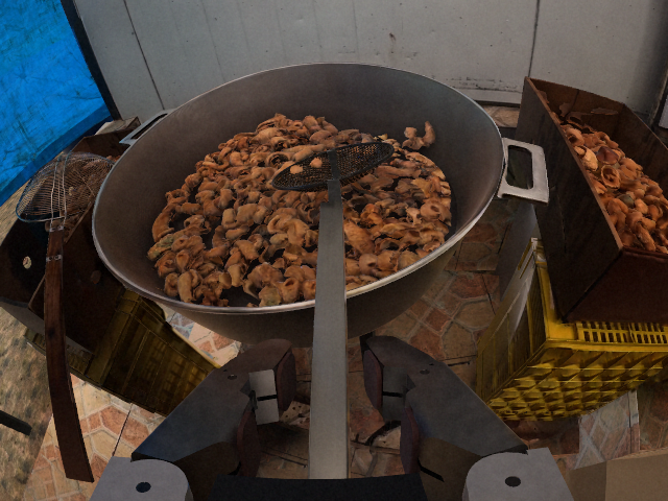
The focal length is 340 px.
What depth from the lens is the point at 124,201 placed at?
0.476m

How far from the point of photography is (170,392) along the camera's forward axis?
2.211 feet

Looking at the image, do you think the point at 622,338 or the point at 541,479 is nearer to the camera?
the point at 541,479

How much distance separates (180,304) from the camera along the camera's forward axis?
0.275 meters

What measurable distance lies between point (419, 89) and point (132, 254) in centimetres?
57.0

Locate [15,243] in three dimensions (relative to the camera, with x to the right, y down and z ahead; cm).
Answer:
(-70.1, -1.5, 50.2)

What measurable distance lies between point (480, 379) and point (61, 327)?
2.849ft

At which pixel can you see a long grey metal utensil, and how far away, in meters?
(331, 357), 0.199 meters

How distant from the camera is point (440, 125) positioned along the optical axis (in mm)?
563

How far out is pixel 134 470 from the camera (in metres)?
0.077

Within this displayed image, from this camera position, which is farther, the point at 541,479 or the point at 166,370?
the point at 166,370

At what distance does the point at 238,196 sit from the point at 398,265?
0.947 feet

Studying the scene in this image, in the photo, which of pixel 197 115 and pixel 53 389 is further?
pixel 197 115

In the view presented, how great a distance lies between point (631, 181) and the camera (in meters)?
0.395

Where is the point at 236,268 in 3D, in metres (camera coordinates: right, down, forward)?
(-0.126, 0.024, 0.423)

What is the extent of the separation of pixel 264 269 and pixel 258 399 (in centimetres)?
26.7

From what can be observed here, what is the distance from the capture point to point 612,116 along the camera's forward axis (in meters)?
0.553

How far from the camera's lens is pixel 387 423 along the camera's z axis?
0.749 m

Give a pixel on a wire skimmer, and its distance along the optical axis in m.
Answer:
(67,403), 0.280 m
